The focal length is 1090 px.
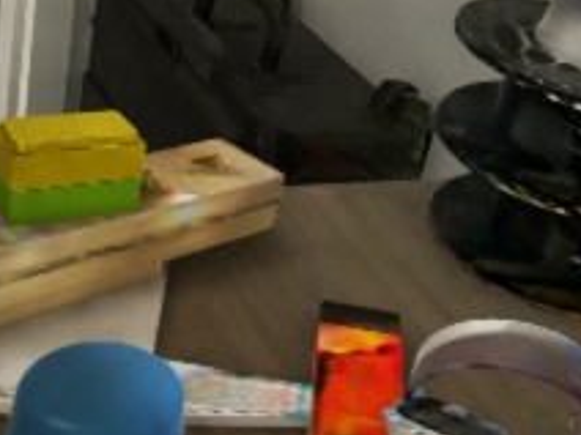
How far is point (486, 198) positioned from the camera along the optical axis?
0.778 m

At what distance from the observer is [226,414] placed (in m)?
0.526

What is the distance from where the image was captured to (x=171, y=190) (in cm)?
60.7

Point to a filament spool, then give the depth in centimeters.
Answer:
(546, 264), 70.5 centimeters

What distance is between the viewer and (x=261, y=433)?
52.9cm

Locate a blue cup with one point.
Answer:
(75,406)

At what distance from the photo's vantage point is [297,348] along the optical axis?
59.2 cm

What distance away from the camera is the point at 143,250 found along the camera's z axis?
0.598m

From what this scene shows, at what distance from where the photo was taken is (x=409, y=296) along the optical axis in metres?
0.654

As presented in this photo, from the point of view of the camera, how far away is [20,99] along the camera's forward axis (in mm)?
1594
